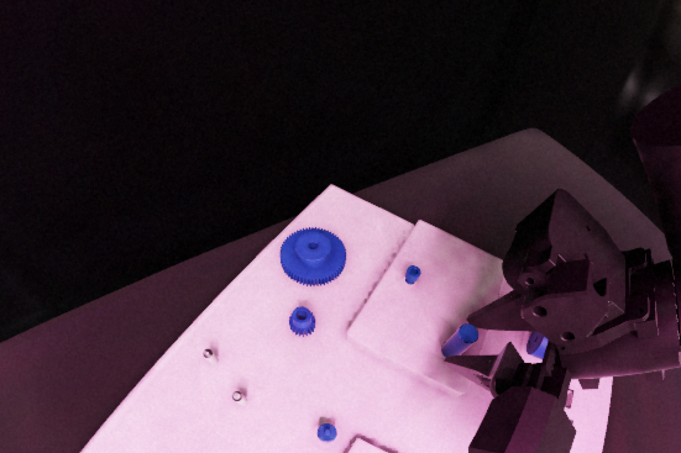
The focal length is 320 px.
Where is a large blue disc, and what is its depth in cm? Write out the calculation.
Location: (318, 267)
Edges: (279, 256), (346, 256)
Apparent size = 346 - 279 = 67 px
Physical size ≈ 6.1 cm
Distance = focal length * physical size / apparent size = 320 * 6.1 / 67 = 29.1 cm
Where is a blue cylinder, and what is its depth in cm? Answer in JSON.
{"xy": [452, 346], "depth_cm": 21.5}
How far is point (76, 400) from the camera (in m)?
0.147
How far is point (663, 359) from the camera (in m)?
0.089
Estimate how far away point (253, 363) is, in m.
0.213
